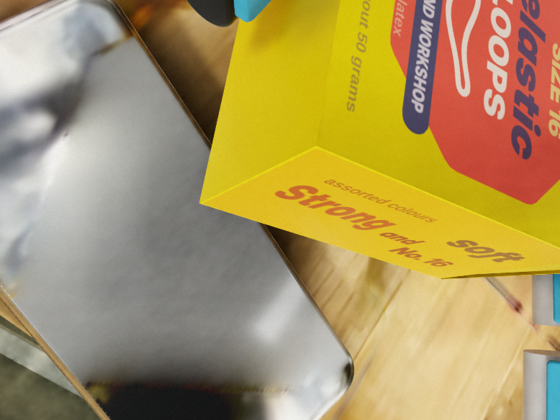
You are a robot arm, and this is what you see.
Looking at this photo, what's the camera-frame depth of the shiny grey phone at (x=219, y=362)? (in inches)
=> 6.7
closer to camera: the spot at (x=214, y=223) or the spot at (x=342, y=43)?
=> spot at (x=342, y=43)
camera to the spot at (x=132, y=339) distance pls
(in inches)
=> 6.3
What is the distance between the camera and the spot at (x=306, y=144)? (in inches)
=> 3.6
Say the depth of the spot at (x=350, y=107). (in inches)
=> 3.7
